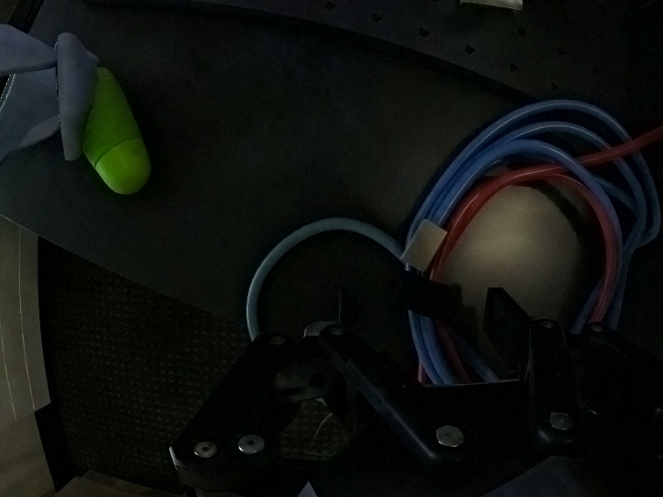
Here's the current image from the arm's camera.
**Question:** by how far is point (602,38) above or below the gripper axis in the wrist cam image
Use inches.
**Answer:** 5.7 inches up in the tool frame.

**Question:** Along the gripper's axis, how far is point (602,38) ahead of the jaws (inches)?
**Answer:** Point (602,38) is 1.8 inches ahead.

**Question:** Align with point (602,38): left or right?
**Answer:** It's right for point (602,38).

